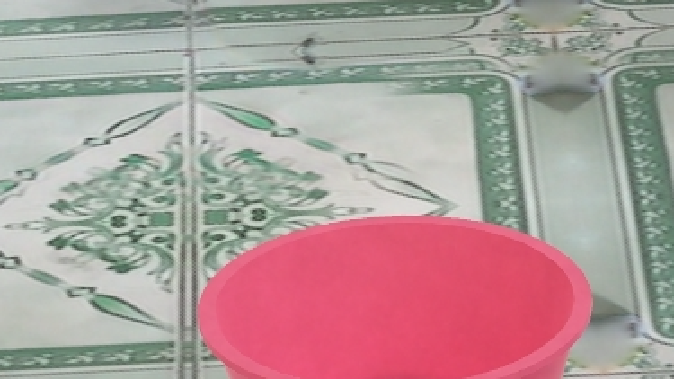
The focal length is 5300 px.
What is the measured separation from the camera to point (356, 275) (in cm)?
382.4

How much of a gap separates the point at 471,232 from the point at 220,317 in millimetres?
207

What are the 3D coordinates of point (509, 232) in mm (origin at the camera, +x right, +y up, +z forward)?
(124, -31, 3797)

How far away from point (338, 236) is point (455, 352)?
0.120 meters

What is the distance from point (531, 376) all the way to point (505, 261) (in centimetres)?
17.8

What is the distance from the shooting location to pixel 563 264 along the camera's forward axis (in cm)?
374.7

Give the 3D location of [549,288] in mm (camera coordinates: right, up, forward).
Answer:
(150, -70, 3759)

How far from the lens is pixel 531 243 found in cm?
378.0

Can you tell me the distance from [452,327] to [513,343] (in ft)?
0.175

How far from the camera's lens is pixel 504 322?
3.802 meters

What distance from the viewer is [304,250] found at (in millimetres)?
3806

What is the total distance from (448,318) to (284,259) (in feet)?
0.422

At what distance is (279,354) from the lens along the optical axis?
379.9cm

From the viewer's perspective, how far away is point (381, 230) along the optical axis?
150.41 inches

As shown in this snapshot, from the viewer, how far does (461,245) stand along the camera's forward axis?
381.2cm

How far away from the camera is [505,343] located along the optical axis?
12.476ft

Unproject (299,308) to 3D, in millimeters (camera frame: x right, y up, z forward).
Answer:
(-27, -85, 3809)

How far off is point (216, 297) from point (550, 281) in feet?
0.782
